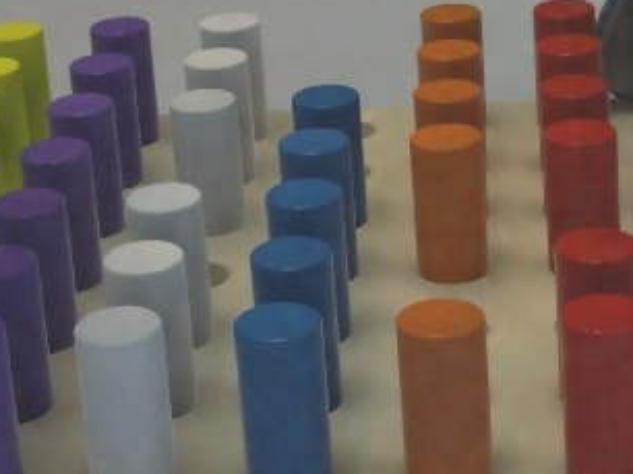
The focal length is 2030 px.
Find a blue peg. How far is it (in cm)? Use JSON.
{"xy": [265, 390], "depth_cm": 32.4}
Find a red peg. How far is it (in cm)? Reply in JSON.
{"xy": [603, 410], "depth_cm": 31.9}
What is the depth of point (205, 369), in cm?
37.5
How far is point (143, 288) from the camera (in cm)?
35.0
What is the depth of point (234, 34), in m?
0.475
